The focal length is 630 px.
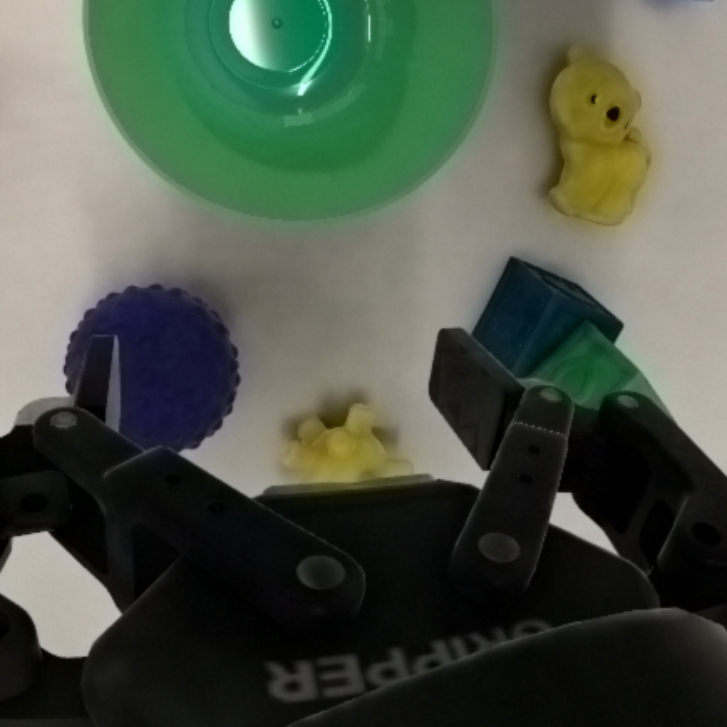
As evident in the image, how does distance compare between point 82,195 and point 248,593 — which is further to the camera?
point 82,195

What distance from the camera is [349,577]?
0.076 m

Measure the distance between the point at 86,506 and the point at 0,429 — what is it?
28.7cm

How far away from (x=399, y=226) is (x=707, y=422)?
1.053 ft

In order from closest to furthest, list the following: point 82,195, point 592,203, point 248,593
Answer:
point 248,593 → point 82,195 → point 592,203

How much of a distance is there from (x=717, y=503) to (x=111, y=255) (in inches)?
11.39

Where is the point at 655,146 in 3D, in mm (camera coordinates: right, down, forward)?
(182, -117, 338)

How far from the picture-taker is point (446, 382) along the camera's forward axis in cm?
16.8

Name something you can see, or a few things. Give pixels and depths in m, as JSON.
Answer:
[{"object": "yellow animal toy", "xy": [605, 118], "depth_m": 0.280}]

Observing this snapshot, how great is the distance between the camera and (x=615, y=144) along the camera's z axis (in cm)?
29.9

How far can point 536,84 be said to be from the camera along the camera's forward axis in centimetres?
30.5

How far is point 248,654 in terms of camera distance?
0.071 m

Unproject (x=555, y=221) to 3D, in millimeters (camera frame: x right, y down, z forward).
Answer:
(113, -75, 346)

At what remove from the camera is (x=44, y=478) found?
0.099m

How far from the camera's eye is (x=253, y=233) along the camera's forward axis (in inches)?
12.26

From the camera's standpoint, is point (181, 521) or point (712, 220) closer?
point (181, 521)

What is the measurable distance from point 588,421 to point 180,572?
3.72 inches

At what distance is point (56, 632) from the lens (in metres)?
0.446
